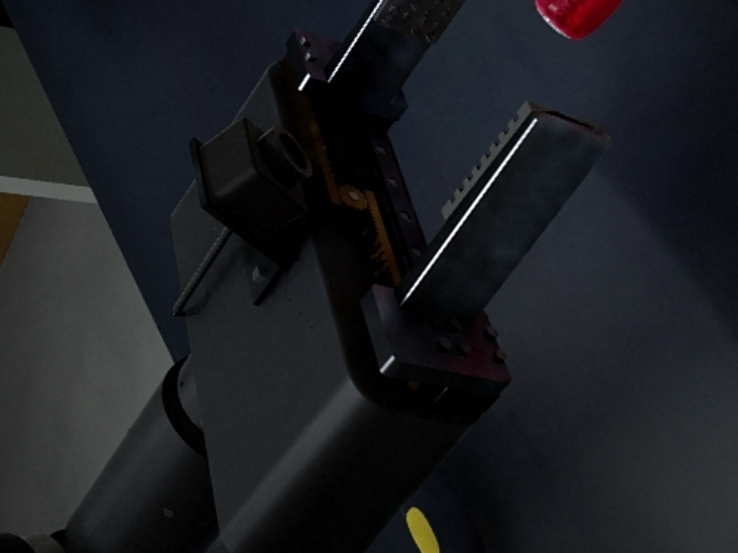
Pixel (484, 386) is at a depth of 32 centimeters.
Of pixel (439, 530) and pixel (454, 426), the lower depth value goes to pixel (454, 426).
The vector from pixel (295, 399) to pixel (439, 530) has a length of 22 centimeters.
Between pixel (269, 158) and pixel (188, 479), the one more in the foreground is pixel (269, 158).
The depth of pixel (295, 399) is 34 centimeters.
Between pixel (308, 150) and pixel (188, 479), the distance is 12 centimeters.
